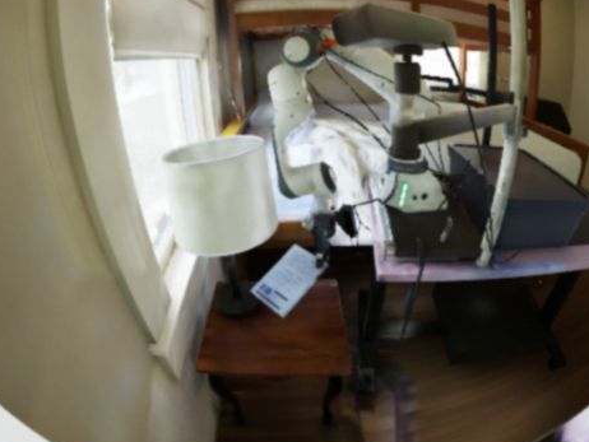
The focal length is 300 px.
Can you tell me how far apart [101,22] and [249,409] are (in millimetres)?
1320

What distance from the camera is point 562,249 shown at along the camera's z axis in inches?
26.67

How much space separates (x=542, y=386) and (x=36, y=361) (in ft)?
5.730

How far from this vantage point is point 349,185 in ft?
3.821

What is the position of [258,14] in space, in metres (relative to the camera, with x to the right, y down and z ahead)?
(-0.179, -1.078, 1.280)

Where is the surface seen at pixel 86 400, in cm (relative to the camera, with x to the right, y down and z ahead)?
(-30.4, 28.0, 31.1)

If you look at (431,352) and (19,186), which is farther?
(431,352)

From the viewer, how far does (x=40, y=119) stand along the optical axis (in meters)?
0.264

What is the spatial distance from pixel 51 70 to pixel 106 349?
1.452ft

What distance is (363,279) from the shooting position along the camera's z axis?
1713mm

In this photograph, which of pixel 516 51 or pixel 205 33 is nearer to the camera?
pixel 516 51

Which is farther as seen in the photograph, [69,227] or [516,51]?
[516,51]

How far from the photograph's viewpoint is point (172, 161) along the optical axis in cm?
72.3

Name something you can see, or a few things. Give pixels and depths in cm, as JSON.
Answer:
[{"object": "bunk bed", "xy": [260, 19], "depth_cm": 129.6}, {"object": "book", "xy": [283, 292], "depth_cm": 79.9}, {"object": "bedside table", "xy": [311, 339], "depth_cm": 79.5}, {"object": "storage tub", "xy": [542, 224], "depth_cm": 65.5}, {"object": "white table lamp", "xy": [230, 209], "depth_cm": 61.9}]

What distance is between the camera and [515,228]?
0.677 meters

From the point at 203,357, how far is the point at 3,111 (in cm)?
73.7

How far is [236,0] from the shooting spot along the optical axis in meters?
1.265

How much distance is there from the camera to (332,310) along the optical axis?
34.94 inches
